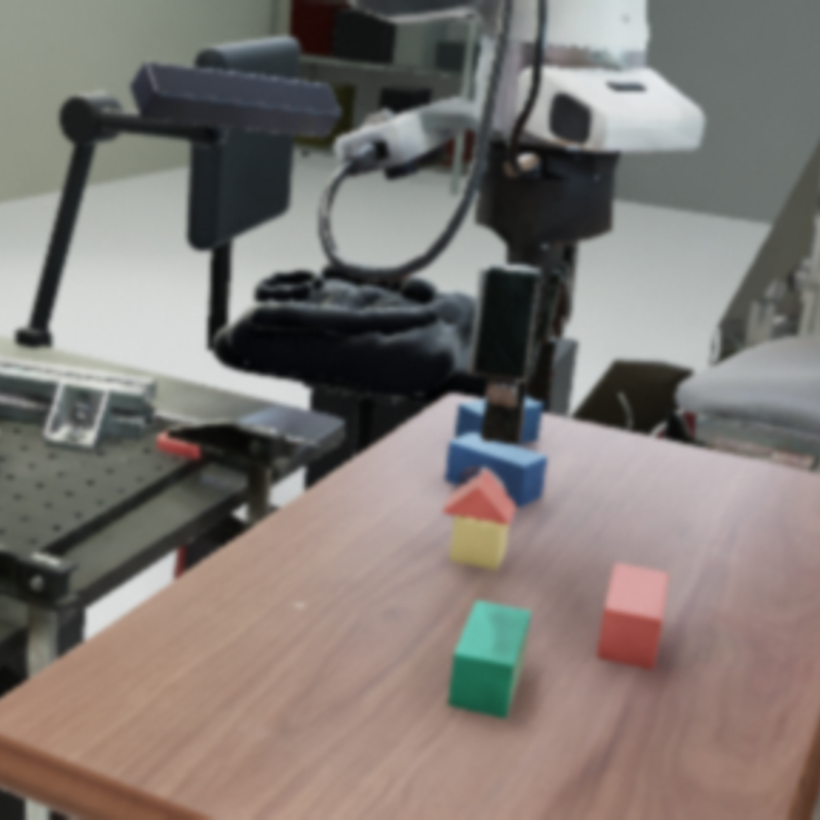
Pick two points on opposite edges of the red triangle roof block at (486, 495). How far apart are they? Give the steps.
True size ≈ 3.3 cm
Edges: (455, 490), (511, 500)
Size in the image = √((511 − 455)² + (500 − 490)²) = 57 px
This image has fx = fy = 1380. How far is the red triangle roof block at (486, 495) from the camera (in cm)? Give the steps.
Depth = focal length × true size ÷ size in the image = 1380 × 3.3 ÷ 57 = 79.9 cm
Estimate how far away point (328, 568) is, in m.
0.796
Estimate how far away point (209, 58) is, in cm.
203.9
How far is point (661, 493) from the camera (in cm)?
93.8
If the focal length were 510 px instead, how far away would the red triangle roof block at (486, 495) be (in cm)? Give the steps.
Depth = focal length × true size ÷ size in the image = 510 × 3.3 ÷ 57 = 29.5 cm
